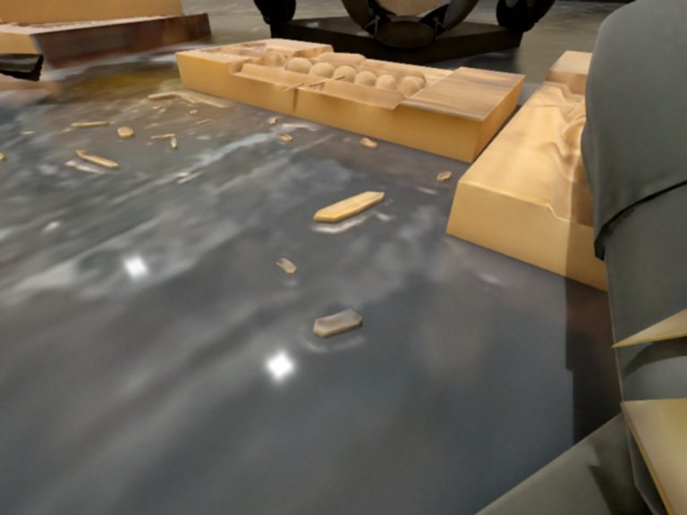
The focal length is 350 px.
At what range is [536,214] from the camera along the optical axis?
12.6 cm

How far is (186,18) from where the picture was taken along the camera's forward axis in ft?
1.807

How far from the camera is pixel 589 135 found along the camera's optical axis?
9.1 centimetres

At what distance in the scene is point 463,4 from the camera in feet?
1.240

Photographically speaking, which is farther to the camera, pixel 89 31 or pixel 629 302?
pixel 89 31

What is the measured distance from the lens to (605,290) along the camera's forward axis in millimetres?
125

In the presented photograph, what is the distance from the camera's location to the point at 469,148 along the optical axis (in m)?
0.207

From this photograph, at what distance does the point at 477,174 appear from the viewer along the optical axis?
0.463 feet

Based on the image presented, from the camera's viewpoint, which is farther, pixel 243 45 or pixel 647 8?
pixel 243 45

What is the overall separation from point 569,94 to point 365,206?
0.215 meters

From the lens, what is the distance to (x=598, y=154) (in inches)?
3.05

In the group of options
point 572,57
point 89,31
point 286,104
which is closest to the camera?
point 286,104

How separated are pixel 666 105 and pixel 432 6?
40.0cm

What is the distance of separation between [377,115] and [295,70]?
3.98 inches

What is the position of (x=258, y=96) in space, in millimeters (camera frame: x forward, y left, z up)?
(287, 71, 133)

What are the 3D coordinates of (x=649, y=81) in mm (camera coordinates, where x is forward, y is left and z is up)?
(84, -74, 42)

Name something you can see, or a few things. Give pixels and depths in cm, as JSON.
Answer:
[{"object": "light wooden carved board", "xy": [348, 84], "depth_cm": 24.5}, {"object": "wood chip", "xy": [354, 202], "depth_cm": 16.7}]

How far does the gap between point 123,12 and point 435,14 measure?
0.431 metres
